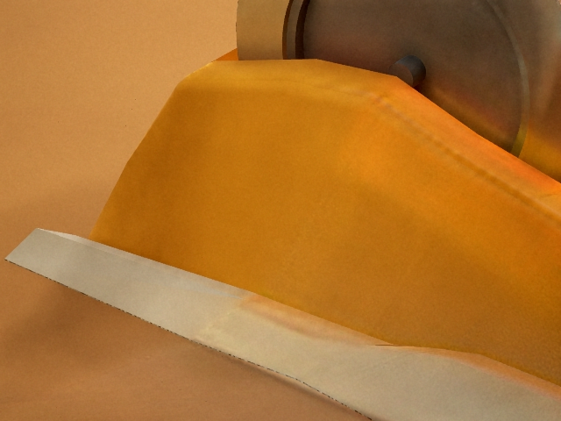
Prompt: Is the gap between the camera and pixel [149, 381] smaller than 0.8 m? Answer yes or no.
Response: yes

Prompt: Would pixel [104, 49] be farther from the viewpoint than pixel [240, 159]? Answer yes or no.
Response: yes

Prompt: What is the distance between pixel [465, 264] and pixel [431, 114], measured point to point, in metres? Reply in plain English.
Response: It's about 0.039 m.

Prompt: Tell me the distance from the viewpoint to pixel [469, 204]. Give it in metres. Reply in plain English.
Response: The depth is 0.504 m.

Prompt: How far is pixel [465, 264] from me, looking through this camera, in metres? Reply in plain English.
Response: Roughly 0.509 m.

Prompt: distance from camera to pixel [431, 114], in metres? Reply in plain English.
Response: It's about 0.514 m away.

